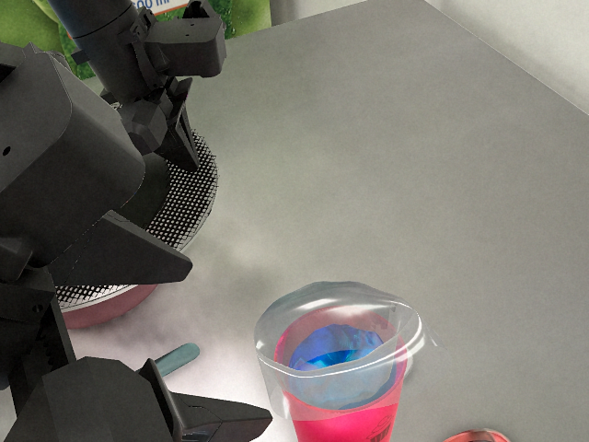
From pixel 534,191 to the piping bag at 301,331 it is 42.6 cm.
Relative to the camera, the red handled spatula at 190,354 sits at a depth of 67.9 cm.
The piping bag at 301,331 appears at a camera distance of 48.1 cm.
